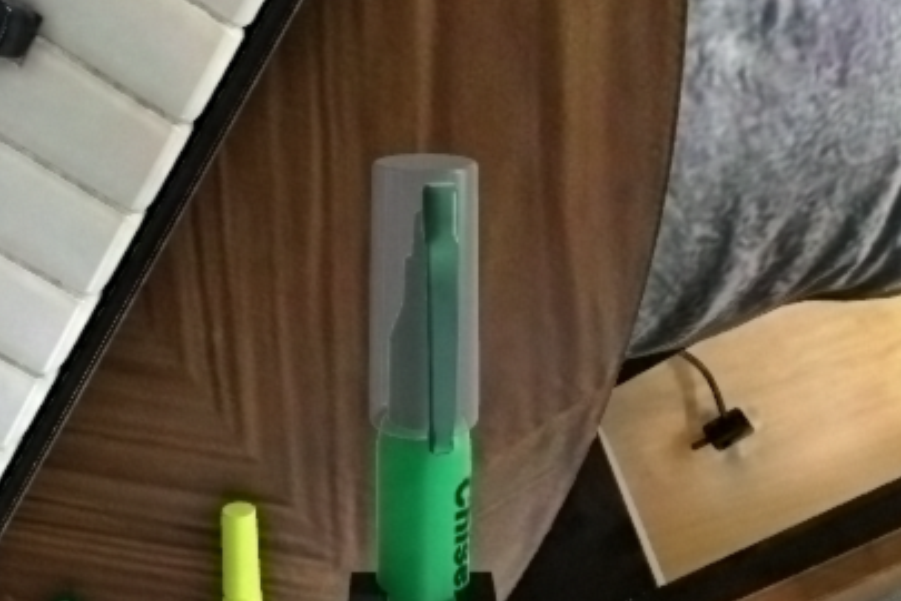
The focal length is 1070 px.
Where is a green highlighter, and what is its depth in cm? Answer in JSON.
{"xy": [441, 390], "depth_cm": 16.5}
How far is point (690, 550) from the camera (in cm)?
137.9
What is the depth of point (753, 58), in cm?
66.9
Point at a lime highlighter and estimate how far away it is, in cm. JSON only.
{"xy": [241, 539], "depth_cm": 25.8}
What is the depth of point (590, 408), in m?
0.255
